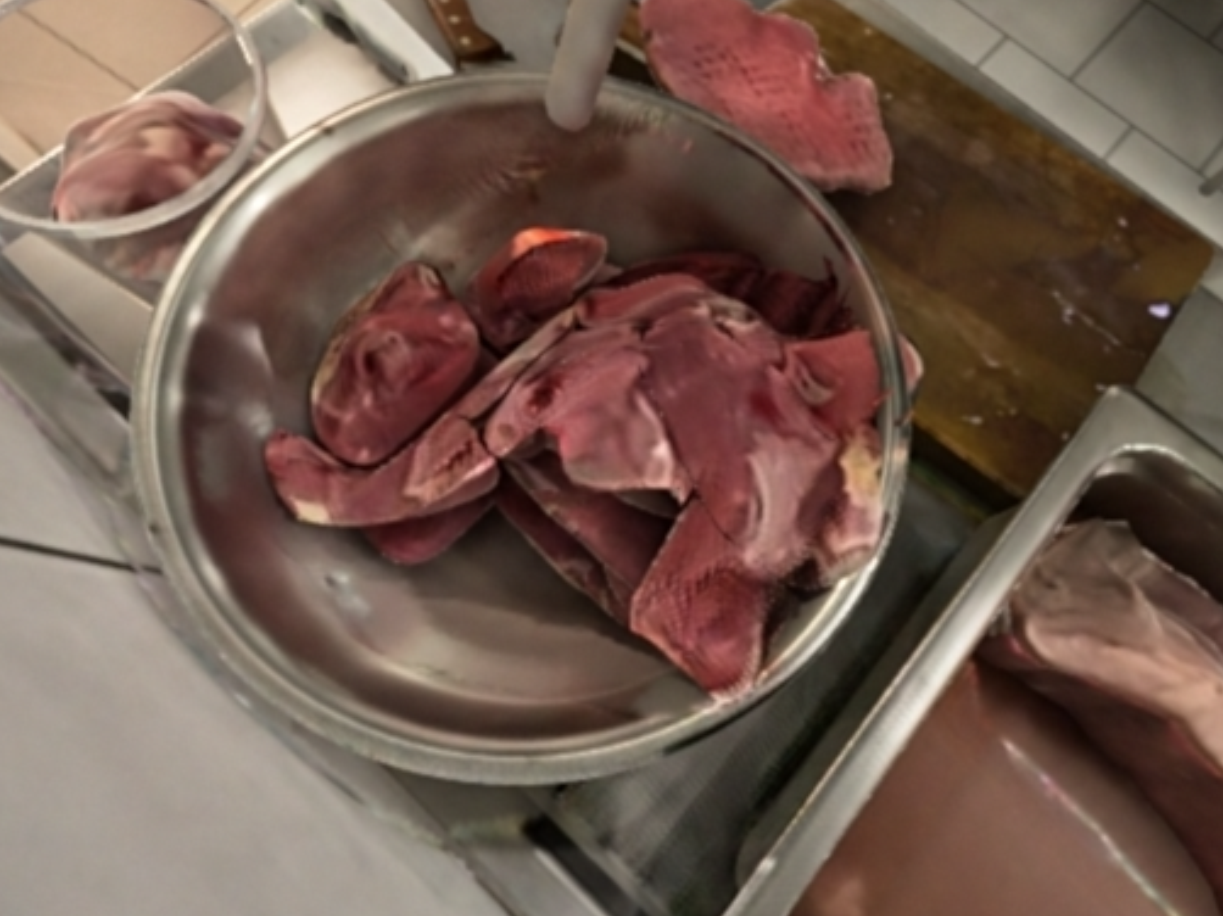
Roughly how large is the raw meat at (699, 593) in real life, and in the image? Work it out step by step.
Real size ≈ 6.0 cm
Edge pixels: (658, 558), (769, 652)
Size in pixels = √((769 - 658)² + (652 - 558)²) = 145 px
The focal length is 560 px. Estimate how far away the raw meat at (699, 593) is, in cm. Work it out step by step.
Distance = focal length × real size / size in pixels = 560 × 6.0 / 145 = 23.2 cm
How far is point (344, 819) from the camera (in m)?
0.212
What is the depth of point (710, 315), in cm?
24.7
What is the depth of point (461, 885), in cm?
23.9
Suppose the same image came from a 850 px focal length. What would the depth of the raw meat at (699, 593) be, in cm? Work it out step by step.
Distance = focal length × real size / size in pixels = 850 × 6.0 / 145 = 35.2 cm
